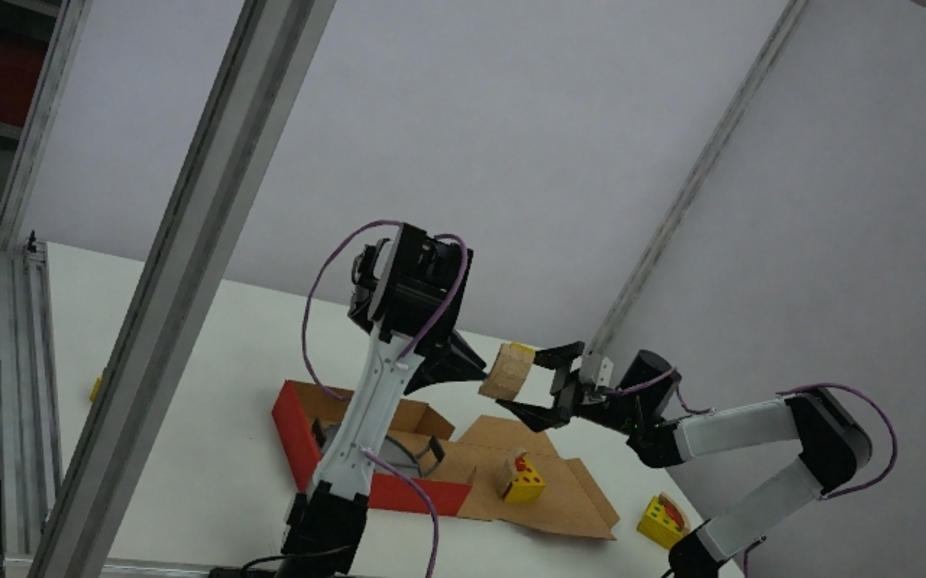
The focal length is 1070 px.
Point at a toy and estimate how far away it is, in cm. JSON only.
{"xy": [525, 489], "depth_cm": 166.6}
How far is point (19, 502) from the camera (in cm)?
127.9
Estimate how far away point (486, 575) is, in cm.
148.2
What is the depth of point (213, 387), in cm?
158.2
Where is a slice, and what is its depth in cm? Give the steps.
Position in the image: (494, 386)
Edge pixels: (494, 399), (521, 345)
Apparent span = √((521 − 494)² + (399 − 345)²) = 60 px
Physical span ≈ 9.3 cm
Distance from the camera = focal length × physical span ÷ apparent span = 1070 × 9.3 ÷ 60 = 165.8 cm
